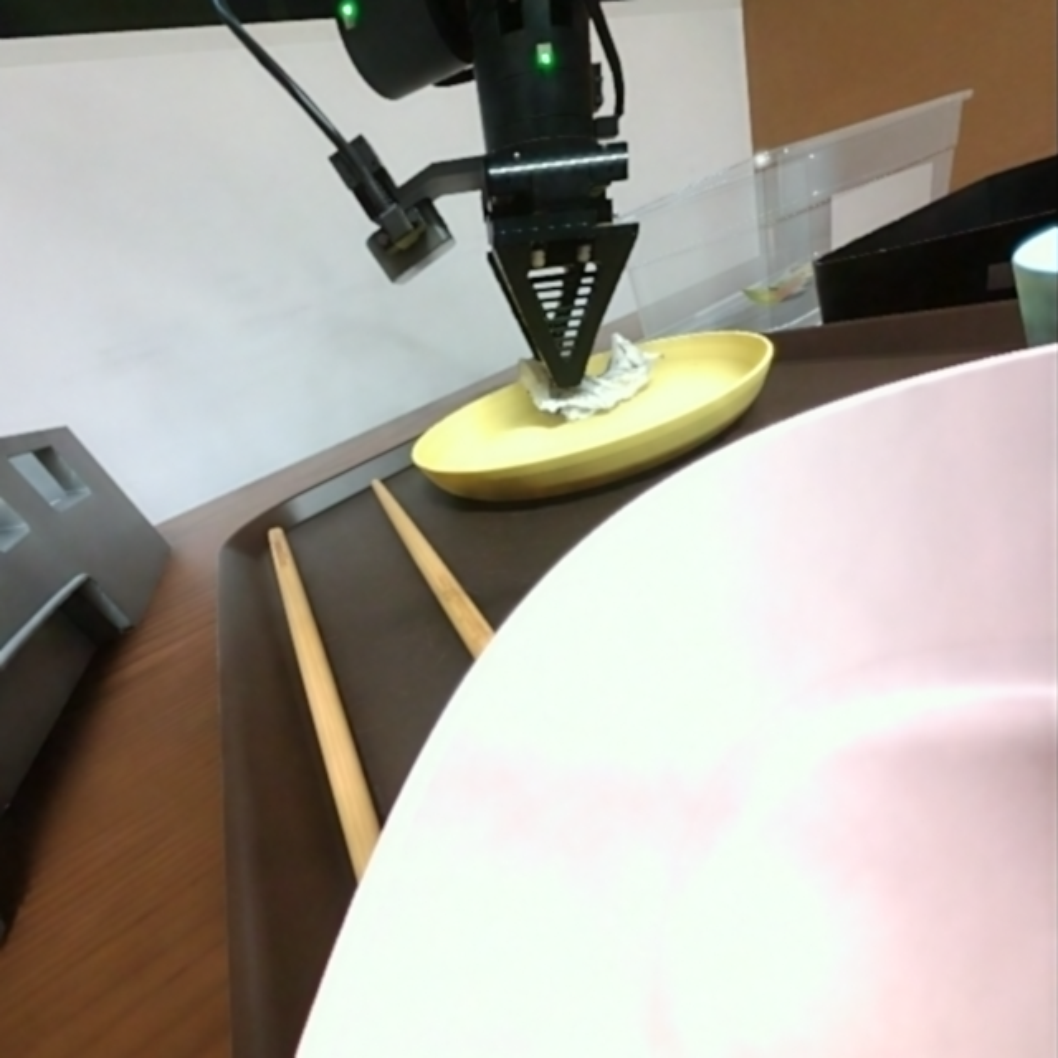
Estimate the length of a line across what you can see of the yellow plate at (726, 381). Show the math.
Physical size ~ 14.4 cm
Edge pixels: (427, 476), (768, 367)
Apparent size = sqrt((768 - 427)**2 + (476 - 367)**2) = 358 px
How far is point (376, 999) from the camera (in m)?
0.03
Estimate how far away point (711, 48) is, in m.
0.70
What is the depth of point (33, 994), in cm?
8.6
